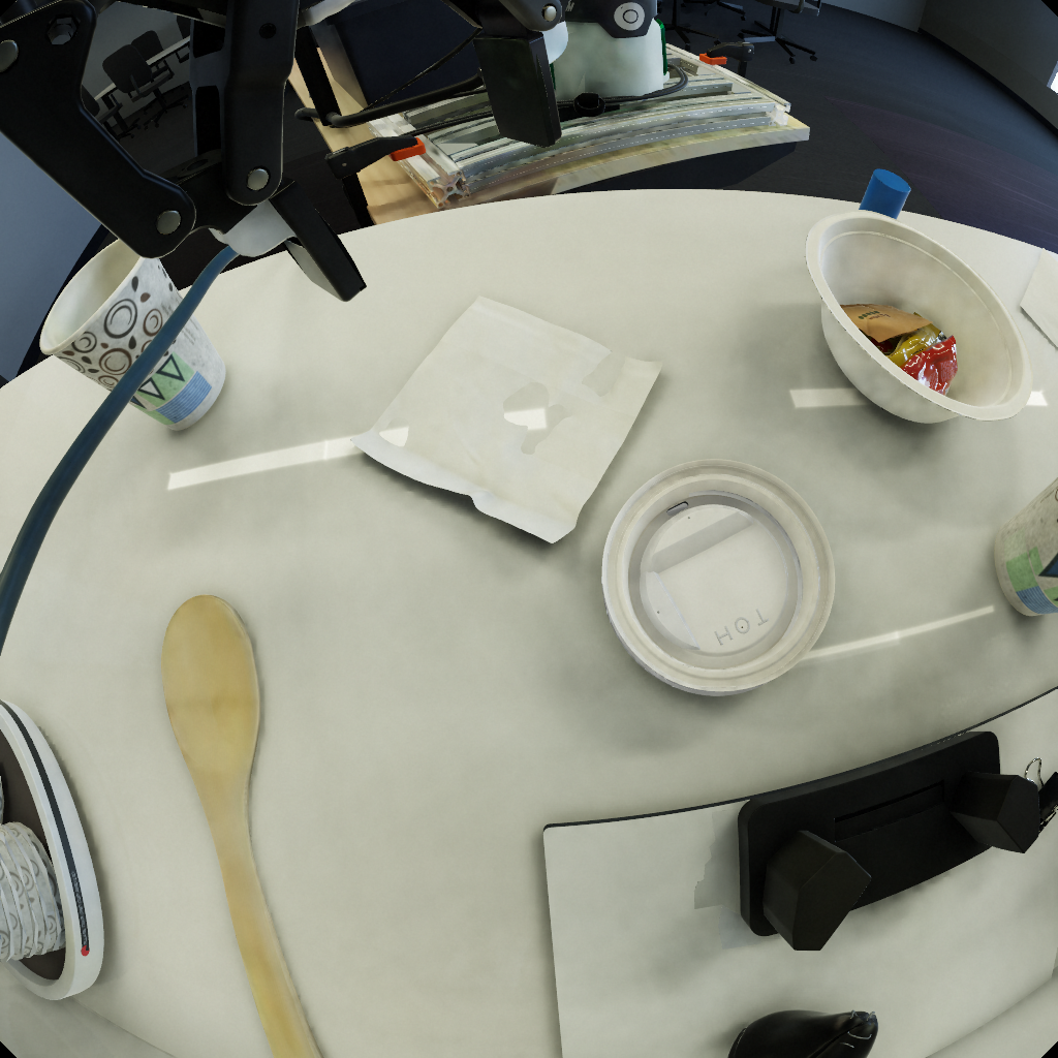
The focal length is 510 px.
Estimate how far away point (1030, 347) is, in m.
0.240
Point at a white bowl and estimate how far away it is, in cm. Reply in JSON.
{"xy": [971, 310], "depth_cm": 21.1}
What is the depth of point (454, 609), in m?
0.221
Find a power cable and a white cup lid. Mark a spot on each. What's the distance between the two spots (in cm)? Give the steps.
Power cable: at (130, 384), depth ≈ 14.8 cm
White cup lid: at (650, 584), depth ≈ 20.0 cm
Difference across the image ≈ 21.7 cm
Depth difference = 20.0 - 14.8 = 5.2 cm
Total distance = √(difference across the image² + depth difference²) = √(21.7² + 5.2²) = 22.3 cm
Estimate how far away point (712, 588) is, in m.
0.196
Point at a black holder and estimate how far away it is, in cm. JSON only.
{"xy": [836, 820], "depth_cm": 15.6}
